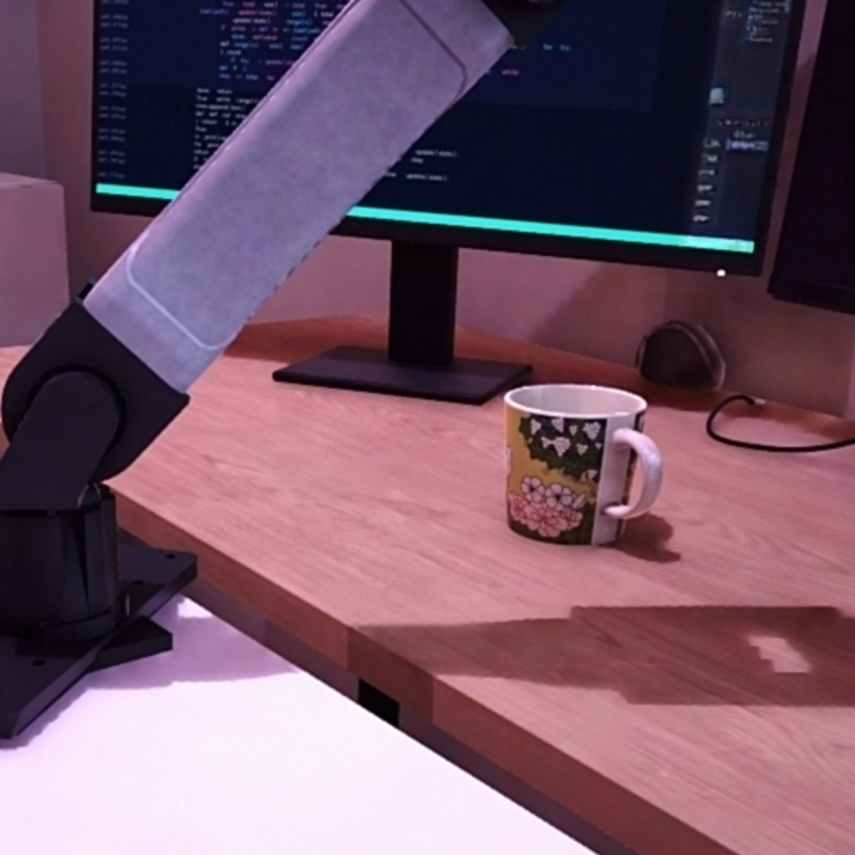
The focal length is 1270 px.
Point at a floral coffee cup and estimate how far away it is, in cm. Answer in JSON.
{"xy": [593, 428], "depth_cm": 71.0}
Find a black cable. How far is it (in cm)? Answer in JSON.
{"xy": [756, 403], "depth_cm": 107.9}
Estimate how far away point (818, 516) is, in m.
0.802
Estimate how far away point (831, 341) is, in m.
1.068
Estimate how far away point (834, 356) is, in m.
1.068
